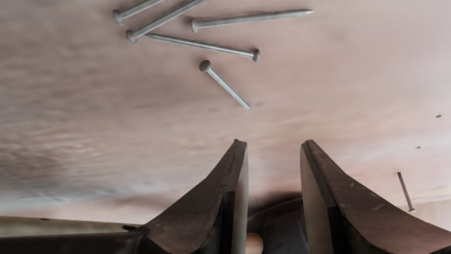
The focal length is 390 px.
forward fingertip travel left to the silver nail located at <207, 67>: 0.015 meters
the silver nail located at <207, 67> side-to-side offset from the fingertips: left by 0.023 meters
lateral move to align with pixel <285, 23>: right by 0.004 meters
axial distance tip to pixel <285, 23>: 0.020 meters
